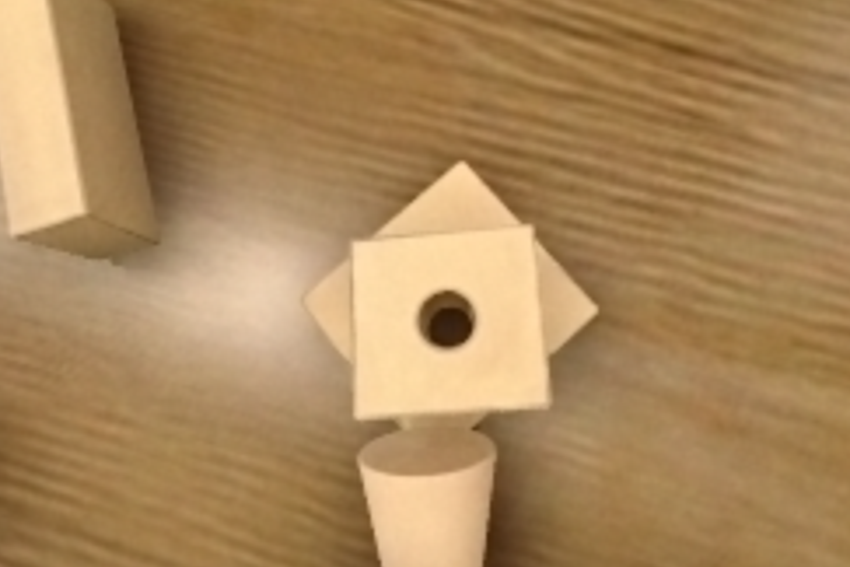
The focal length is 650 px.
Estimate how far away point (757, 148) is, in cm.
14.9
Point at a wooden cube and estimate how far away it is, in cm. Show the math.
Pixel: (397, 330)
Opposite edges: (349, 329), (541, 315)
Size in the image = √((541 − 349)² + (329 − 315)²) = 193 px
Real size ≈ 3.1 cm
Distance from the camera = focal length × real size ÷ size in the image = 650 × 3.1 ÷ 193 = 10.4 cm
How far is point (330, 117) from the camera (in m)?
0.151
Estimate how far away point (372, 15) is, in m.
0.156
